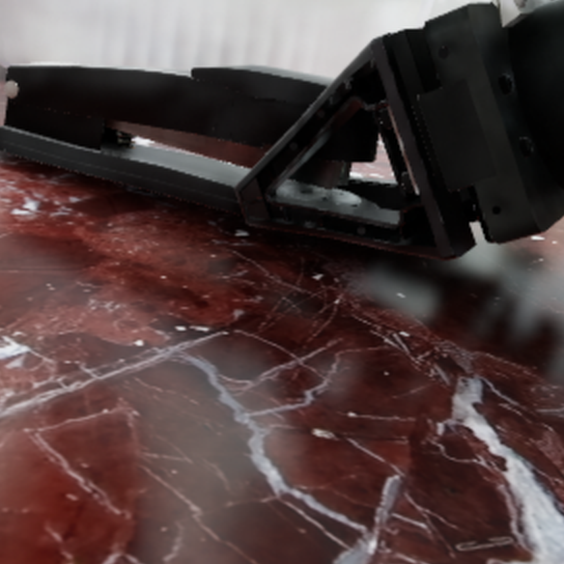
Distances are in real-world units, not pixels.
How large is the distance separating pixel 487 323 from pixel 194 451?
0.122m

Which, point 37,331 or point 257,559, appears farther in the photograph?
point 37,331

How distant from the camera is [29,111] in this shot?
0.418 meters

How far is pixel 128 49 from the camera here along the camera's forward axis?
1.813 feet

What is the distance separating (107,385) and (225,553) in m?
0.068

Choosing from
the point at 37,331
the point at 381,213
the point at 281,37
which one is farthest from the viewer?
the point at 281,37

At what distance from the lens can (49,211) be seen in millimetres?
368

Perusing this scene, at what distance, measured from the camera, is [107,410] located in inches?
9.52

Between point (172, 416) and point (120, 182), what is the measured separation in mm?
168

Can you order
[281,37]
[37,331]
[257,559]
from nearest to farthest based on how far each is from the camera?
[257,559], [37,331], [281,37]

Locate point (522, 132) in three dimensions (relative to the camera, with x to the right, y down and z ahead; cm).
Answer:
(6.7, -4.2, 31.0)

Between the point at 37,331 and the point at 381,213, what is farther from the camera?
the point at 381,213

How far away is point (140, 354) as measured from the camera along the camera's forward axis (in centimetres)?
27.1

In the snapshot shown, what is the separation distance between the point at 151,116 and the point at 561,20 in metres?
0.148

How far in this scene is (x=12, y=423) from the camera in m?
0.231

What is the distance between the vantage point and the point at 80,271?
31.9 centimetres

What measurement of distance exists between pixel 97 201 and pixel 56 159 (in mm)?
33

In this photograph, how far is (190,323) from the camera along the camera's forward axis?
0.293 m

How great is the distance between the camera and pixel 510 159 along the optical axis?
0.298 metres

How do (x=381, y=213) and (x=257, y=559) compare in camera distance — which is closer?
(x=257, y=559)

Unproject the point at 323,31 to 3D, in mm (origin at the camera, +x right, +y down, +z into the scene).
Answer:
(21, -126, 559)

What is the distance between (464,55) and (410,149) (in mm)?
33

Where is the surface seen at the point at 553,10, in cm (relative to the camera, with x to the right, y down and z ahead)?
(7.8, -7.8, 32.0)
